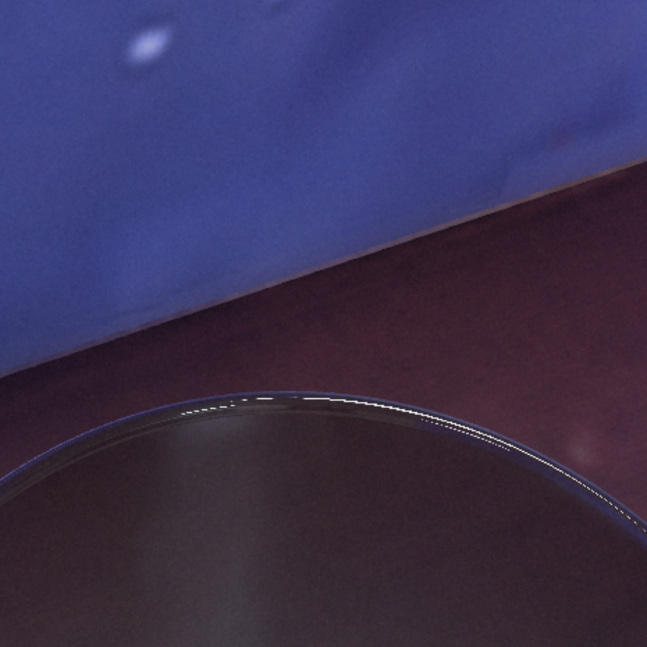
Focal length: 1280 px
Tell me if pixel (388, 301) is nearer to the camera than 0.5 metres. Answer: yes
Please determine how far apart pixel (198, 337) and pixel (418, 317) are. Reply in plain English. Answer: The 3D distance between pixel (198, 337) and pixel (418, 317) comes to 0.043 metres.
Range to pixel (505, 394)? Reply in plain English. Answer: As far as I can tell, pixel (505, 394) is 0.239 metres from the camera.
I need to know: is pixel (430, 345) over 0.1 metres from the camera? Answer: yes
